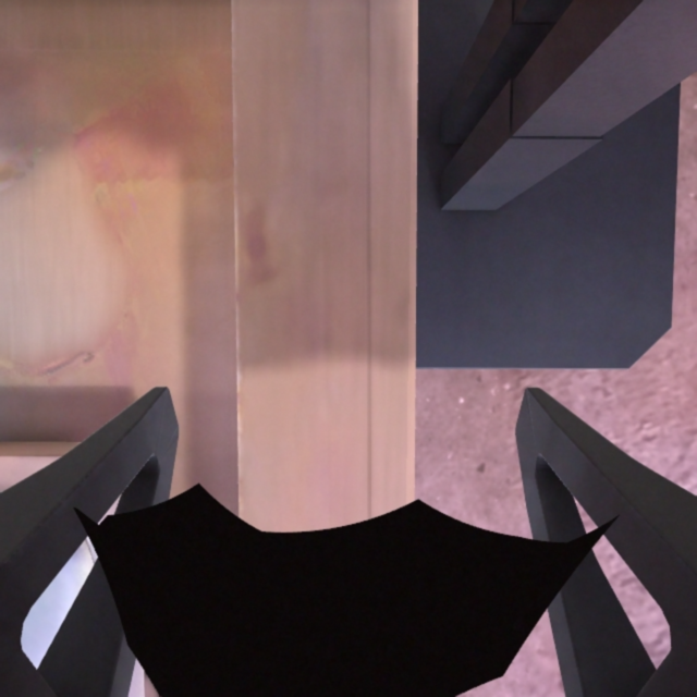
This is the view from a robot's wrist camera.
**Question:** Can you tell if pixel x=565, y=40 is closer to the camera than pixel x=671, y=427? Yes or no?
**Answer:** Yes.

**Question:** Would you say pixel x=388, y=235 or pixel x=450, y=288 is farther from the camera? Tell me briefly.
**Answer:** I'd go with pixel x=450, y=288.

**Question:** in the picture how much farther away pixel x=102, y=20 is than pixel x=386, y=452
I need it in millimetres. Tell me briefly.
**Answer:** Around 63 millimetres deeper.

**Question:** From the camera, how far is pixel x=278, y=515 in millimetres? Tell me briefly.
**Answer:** I'd say 166 millimetres.

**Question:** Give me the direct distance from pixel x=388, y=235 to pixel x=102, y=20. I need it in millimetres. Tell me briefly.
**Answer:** That's roughly 158 millimetres.

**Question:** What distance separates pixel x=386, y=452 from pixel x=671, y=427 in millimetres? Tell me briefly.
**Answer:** The distance is about 1133 millimetres.

